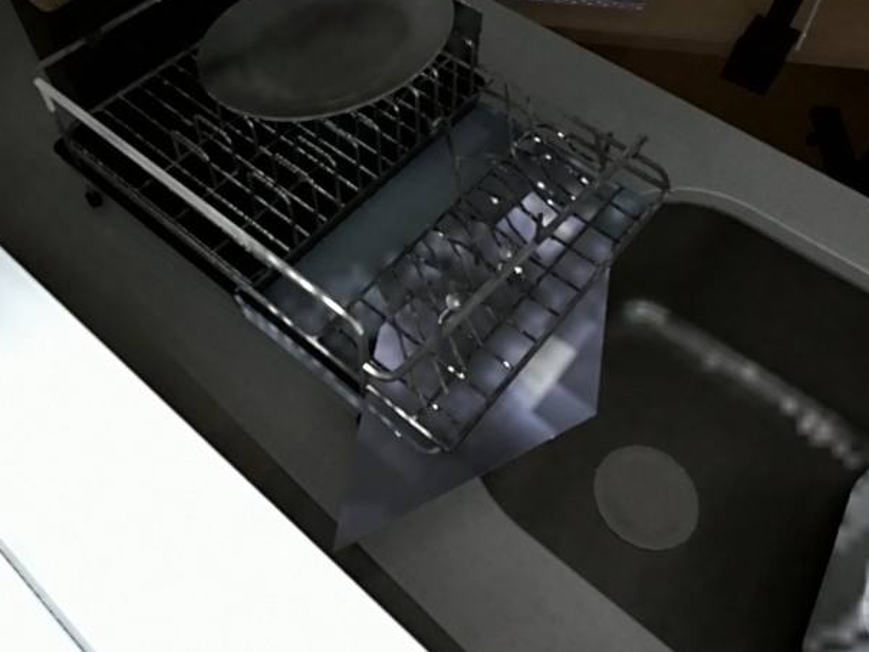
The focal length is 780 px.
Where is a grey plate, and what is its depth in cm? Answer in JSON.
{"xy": [321, 36], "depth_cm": 69.7}
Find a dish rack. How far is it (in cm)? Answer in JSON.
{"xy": [451, 325], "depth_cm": 55.1}
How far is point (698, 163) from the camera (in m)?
0.795
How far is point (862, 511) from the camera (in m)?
0.738
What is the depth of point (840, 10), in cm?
119.1
